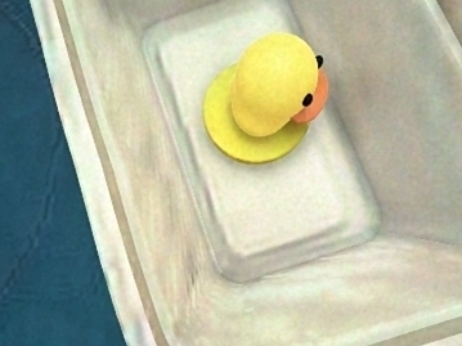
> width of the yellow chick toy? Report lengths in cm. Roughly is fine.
4
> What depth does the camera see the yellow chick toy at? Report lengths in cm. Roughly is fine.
9
